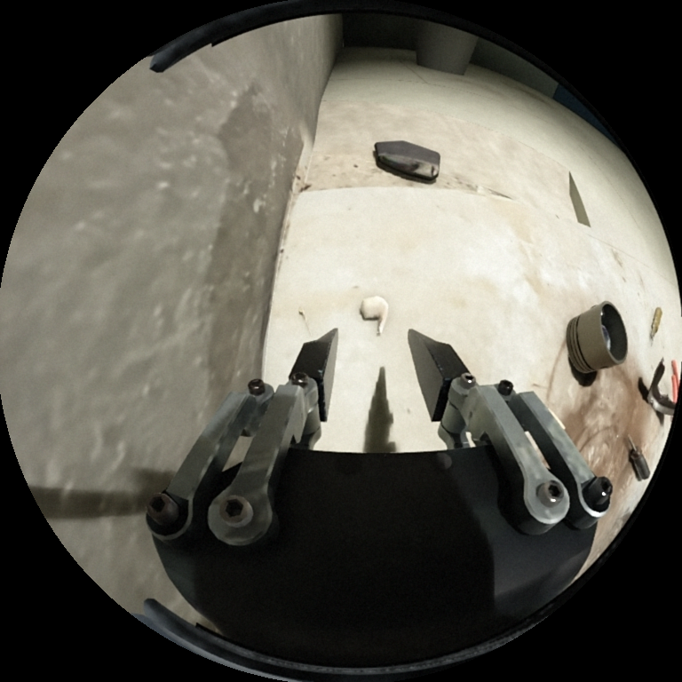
how should the end effector move to reach the piston, relative to itself
Measure in inches. Roughly is fine. Leave out the unit. Use signs: + is right and down and forward.
Answer: +8, +1, +1
How much higher or lower than the tool line is the point at (582, 362), as seen by the wrist camera, in inches? Roughly is fine. Leave out the unit. Positive means down.
Answer: +1
Horizontal and vertical move so the jaws point at the point at (602, 320), in inches? Roughly is fine. Leave out the unit. Use signs: + is right and down.
Answer: +10, -1
would 1 in of forward travel leave the gripper short of the cream scrap
Answer: yes
State whether the point at (582, 362) appears left or right of the gripper.
Answer: right
